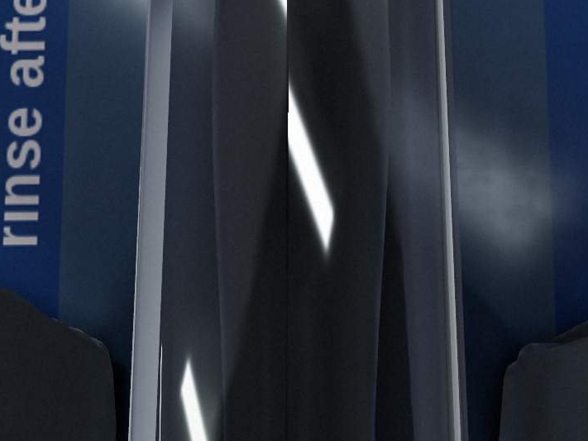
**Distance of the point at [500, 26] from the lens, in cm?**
Relative to the camera, the point at [500, 26] sits at a depth of 8.7 cm.

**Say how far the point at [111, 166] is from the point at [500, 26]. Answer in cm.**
A string stretched from the point at [111, 166] to the point at [500, 26] would measure 4.3 cm.

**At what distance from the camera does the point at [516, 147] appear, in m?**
The point at [516, 147] has a depth from the camera of 0.085 m.

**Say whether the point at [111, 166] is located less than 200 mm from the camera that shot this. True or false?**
True.

